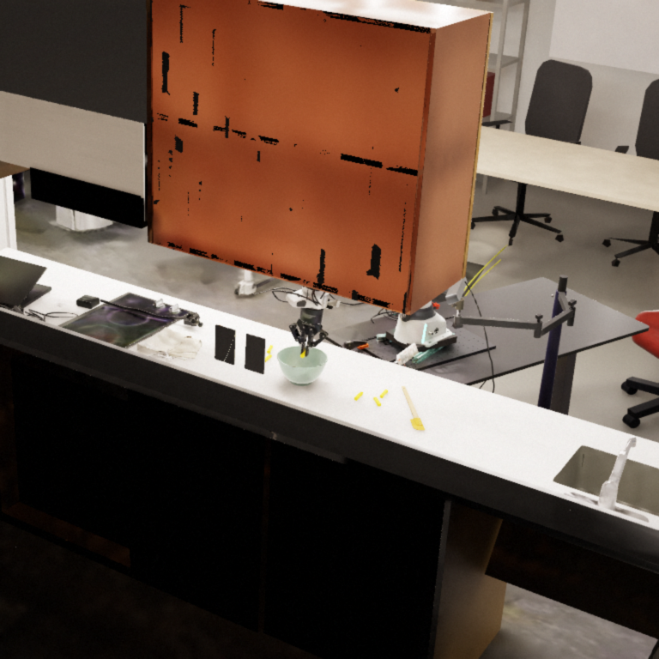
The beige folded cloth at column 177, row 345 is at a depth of 4.10 m.
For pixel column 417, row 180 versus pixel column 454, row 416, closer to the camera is pixel column 417, row 180.
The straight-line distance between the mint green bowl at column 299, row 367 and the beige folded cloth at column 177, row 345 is 0.51 m.
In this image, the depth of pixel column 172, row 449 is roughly 3.88 m.
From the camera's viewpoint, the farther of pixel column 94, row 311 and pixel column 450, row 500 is pixel column 94, row 311.
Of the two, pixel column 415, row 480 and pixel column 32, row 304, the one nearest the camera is pixel column 415, row 480.
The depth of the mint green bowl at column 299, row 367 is 3.83 m.
